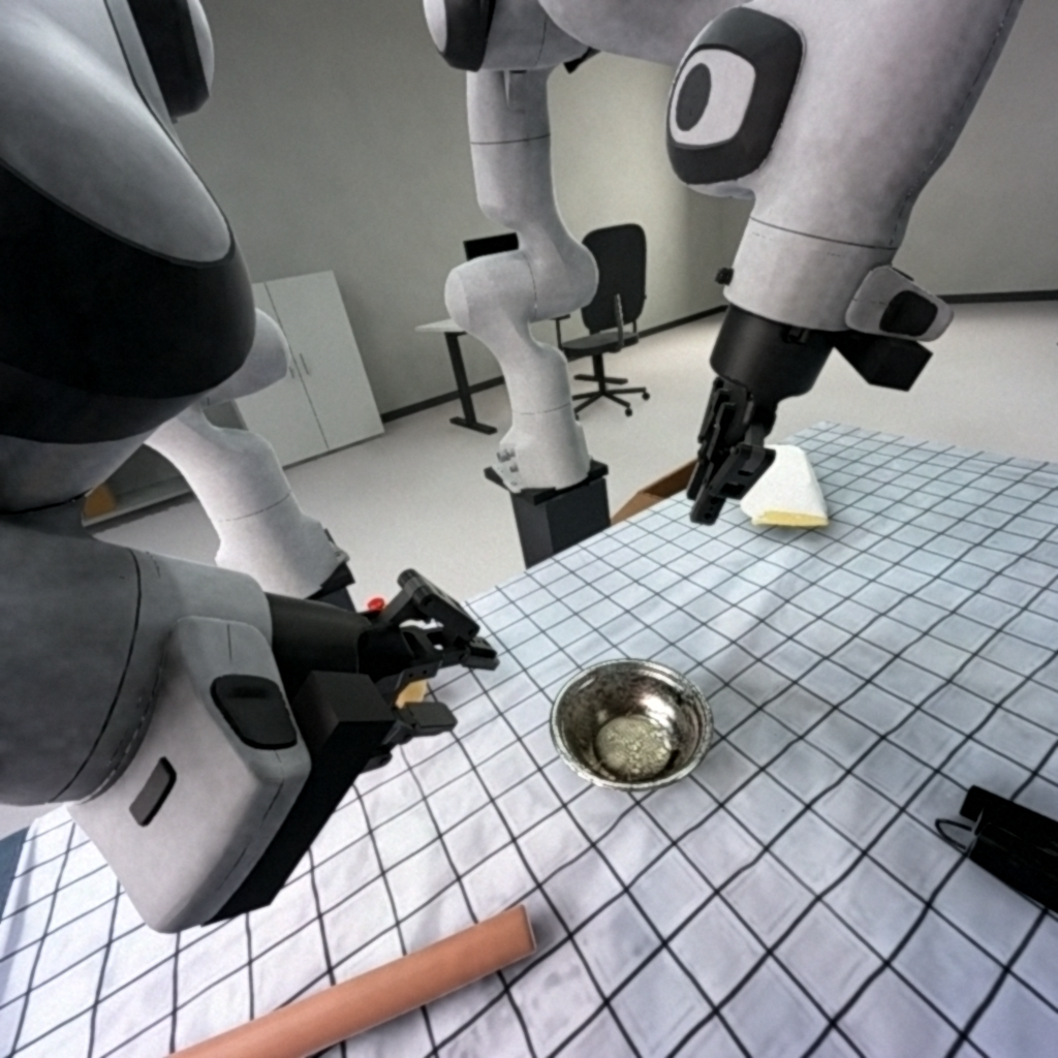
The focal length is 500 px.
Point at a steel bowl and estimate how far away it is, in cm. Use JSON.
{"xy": [638, 723], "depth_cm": 45.5}
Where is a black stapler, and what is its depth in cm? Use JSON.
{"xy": [1019, 861], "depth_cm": 29.5}
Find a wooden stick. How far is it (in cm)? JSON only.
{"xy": [390, 996], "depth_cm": 29.4}
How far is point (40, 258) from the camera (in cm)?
10.7
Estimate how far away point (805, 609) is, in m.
0.548
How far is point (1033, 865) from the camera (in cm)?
29.2
